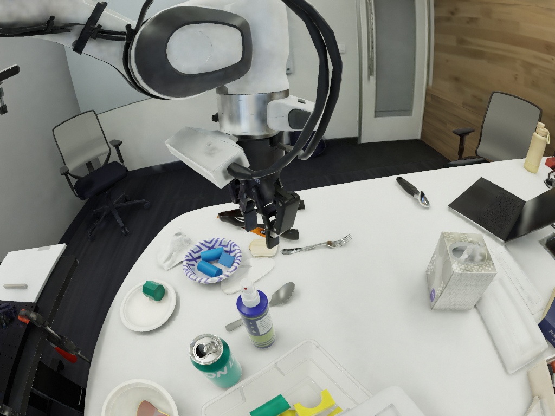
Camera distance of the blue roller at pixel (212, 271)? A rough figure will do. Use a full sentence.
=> The distance from the camera to the blue roller at pixel (212, 271) is 0.59 m.
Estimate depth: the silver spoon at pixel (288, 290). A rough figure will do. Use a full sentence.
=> The scene depth at the silver spoon at pixel (288, 290) is 0.55 m.
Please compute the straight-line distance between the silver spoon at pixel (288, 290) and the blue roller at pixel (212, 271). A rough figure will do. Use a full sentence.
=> The vector from the silver spoon at pixel (288, 290) to the blue roller at pixel (212, 271) has a length of 0.18 m.
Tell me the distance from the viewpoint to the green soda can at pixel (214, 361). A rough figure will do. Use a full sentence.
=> The green soda can at pixel (214, 361) sits 0.32 m from the camera.
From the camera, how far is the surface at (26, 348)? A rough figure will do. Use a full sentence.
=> Measured from the camera, the surface at (26, 348) is 0.28 m away.
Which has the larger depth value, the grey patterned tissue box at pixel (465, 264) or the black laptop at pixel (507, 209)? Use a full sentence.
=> Between the black laptop at pixel (507, 209) and the grey patterned tissue box at pixel (465, 264), the one that lies farther from the camera is the black laptop.
